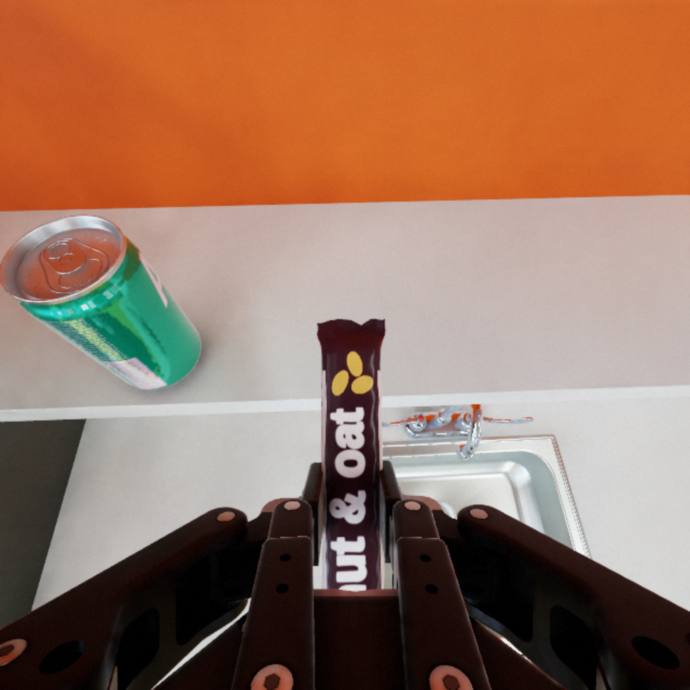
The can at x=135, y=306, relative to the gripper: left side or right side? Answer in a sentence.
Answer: To line up with the can at x=135, y=306, the gripper must shift left.
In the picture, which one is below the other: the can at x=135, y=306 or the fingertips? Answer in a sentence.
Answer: The fingertips appear below the can at x=135, y=306 in the picture.
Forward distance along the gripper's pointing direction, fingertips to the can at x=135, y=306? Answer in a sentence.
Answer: The approach depth from the fingertips to the can at x=135, y=306 is about 26 millimeters.
